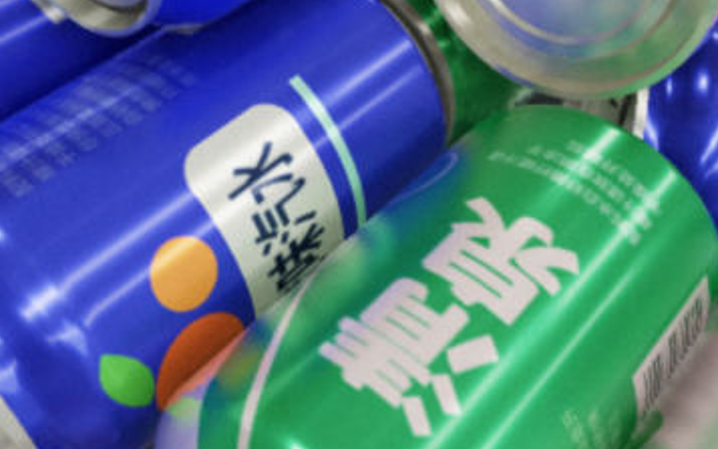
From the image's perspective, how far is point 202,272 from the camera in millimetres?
145

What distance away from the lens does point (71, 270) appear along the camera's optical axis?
0.433 ft

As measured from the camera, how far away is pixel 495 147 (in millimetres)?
166

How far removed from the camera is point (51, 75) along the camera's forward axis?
0.584 feet

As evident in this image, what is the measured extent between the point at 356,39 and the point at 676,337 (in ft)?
0.275

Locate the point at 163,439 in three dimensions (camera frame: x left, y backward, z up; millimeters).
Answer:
(31, -135, -34)

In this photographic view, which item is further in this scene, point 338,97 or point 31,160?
point 338,97

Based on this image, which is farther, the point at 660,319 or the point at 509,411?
the point at 660,319

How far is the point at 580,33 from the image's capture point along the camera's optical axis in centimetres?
16.7

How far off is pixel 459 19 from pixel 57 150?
8.9cm

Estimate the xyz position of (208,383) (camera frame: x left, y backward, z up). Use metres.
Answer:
(0.024, -0.133, -0.025)

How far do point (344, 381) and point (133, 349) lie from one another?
3.7 centimetres

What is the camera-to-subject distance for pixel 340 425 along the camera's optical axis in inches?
4.75

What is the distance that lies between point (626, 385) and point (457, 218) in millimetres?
40

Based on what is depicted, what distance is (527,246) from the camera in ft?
0.474

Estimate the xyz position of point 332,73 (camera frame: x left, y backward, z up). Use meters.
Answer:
(0.005, -0.166, 0.030)

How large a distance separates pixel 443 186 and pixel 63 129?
0.069 meters

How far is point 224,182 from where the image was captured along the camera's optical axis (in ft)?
0.488

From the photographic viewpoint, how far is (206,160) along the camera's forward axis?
5.83 inches
